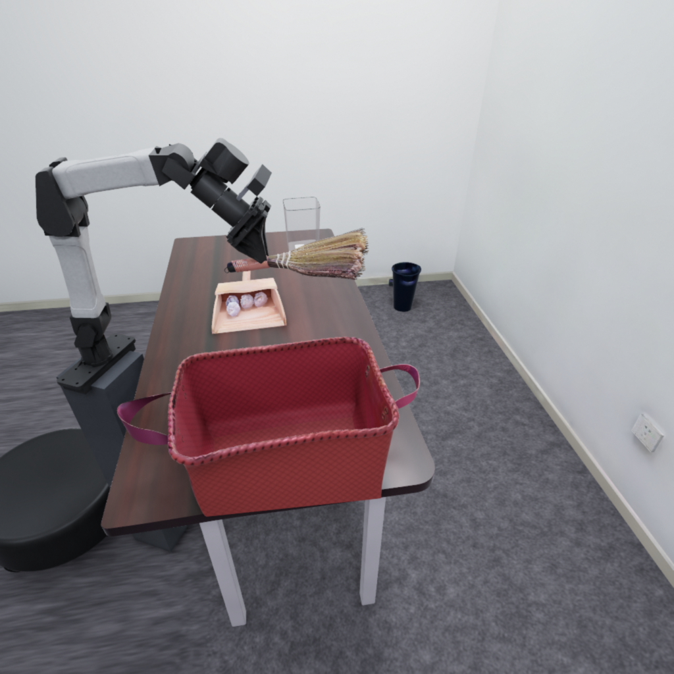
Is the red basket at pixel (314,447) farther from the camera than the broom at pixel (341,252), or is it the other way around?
The broom

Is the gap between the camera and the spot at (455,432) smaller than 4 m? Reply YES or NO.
YES

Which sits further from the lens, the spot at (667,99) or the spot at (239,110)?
The spot at (239,110)

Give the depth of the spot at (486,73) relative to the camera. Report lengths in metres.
2.27 m

